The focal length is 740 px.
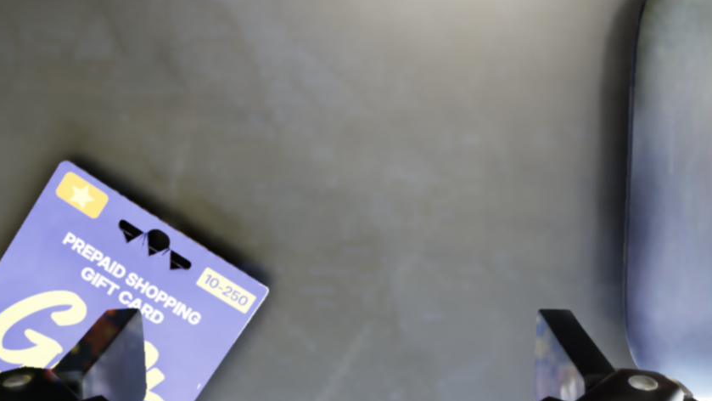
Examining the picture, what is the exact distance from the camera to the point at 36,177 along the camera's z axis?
28.4 centimetres

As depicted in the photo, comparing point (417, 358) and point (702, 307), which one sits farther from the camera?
point (417, 358)

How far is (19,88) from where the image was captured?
278 millimetres

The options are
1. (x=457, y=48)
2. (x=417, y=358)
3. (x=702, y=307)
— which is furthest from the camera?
(x=417, y=358)

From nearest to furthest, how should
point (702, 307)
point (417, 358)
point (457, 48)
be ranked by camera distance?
1. point (702, 307)
2. point (457, 48)
3. point (417, 358)

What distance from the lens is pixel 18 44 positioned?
0.275 metres

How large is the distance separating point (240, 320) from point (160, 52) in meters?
0.107

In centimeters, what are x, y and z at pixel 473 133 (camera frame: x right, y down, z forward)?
(4.5, -2.6, 28.5)

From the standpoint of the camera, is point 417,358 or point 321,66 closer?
point 321,66

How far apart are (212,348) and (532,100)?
15.7 cm

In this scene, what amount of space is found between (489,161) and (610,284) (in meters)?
0.071

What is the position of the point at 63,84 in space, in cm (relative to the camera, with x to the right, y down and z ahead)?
(-11.0, -4.3, 27.8)

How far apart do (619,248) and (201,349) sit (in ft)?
0.557

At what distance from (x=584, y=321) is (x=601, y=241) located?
33 mm

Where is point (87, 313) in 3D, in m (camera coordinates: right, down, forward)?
(-0.104, 0.044, 0.289)

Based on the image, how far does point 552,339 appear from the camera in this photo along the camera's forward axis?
148 mm

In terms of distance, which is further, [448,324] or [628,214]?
[448,324]

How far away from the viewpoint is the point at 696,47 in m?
0.239

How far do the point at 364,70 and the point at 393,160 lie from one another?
0.118 ft

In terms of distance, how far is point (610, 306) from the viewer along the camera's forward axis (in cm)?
29.9

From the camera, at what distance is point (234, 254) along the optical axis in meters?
0.292

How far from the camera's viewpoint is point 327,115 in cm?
28.3

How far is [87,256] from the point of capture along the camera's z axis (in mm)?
284
